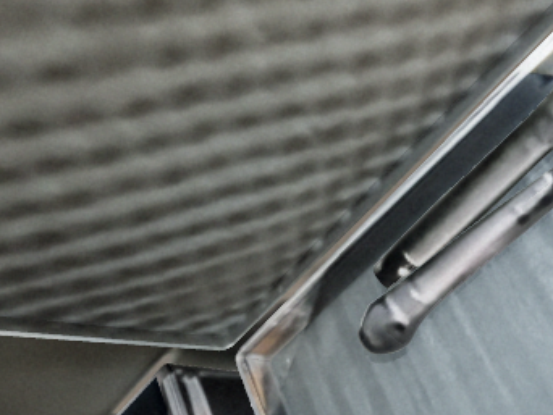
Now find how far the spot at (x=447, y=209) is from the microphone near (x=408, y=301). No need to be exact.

It comes to 9 cm.

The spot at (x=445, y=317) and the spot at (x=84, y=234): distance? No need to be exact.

About 33 cm.

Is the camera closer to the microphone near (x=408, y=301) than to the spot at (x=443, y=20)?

Nope

